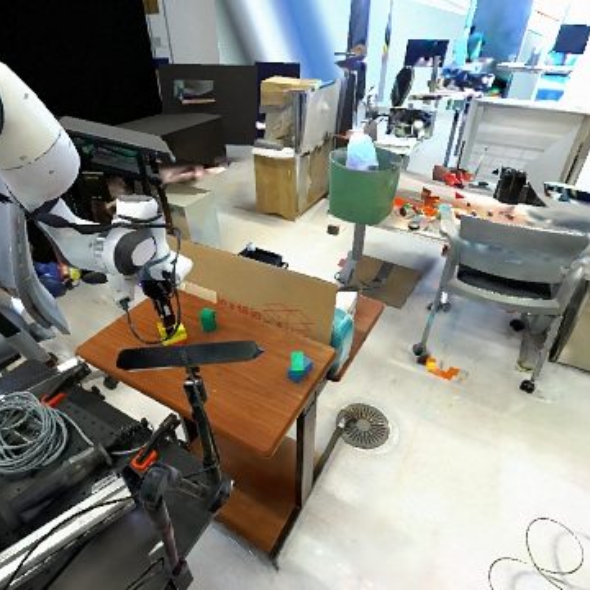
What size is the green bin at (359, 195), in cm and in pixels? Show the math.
Physical size ≈ 40.8 cm
Edges: (366, 134), (366, 224)
Apparent size = 224 − 134 = 90 px
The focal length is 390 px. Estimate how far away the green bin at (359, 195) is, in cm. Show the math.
Distance from the camera = focal length × physical size / apparent size = 390 × 40.8 / 90 = 176.8 cm
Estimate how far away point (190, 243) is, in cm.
117.2
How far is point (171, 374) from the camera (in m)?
0.948
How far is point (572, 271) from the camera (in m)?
1.544
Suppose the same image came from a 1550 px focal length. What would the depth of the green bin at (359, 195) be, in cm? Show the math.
Distance from the camera = focal length × physical size / apparent size = 1550 × 40.8 / 90 = 702.7 cm
